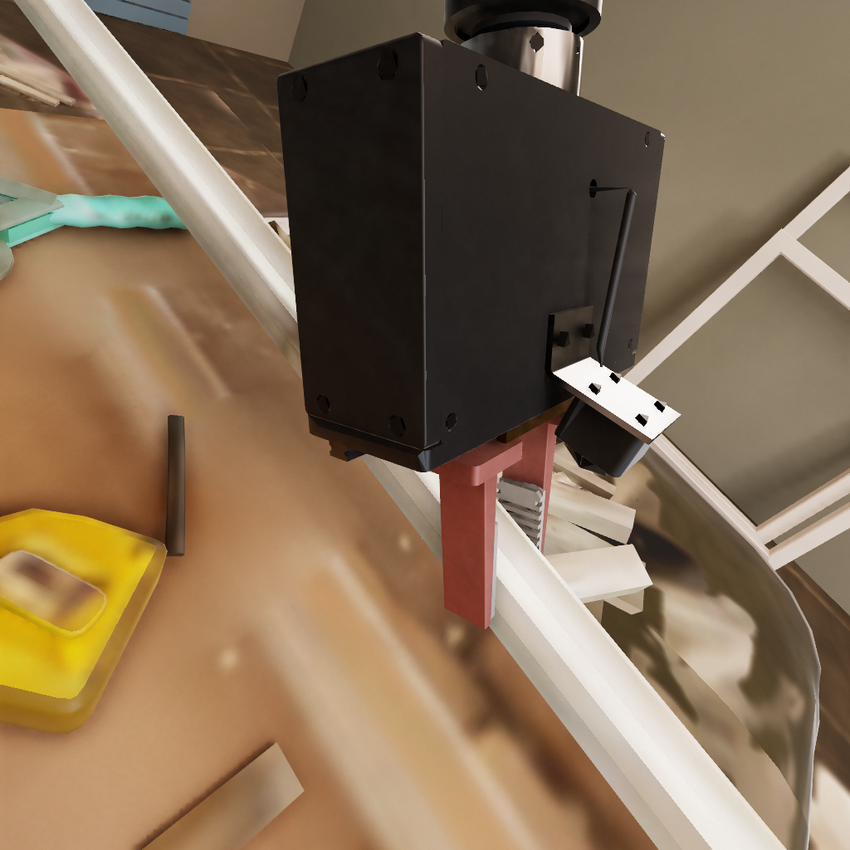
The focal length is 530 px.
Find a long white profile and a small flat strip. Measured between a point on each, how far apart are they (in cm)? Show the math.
Long white profile: pixel (690, 794), depth ≈ 17.3 cm
Small flat strip: pixel (247, 815), depth ≈ 16.9 cm
Gap in the image plane ≈ 14.3 cm
Depth gap = 17.3 - 16.9 = 0.4 cm
Distance = √(gap in the image plane² + depth gap²) = √(14.3² + 0.4²) = 14.3 cm
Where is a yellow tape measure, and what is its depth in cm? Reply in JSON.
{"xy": [63, 571], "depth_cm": 16.5}
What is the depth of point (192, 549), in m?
0.22
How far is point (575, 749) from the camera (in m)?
0.24
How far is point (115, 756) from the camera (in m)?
0.17
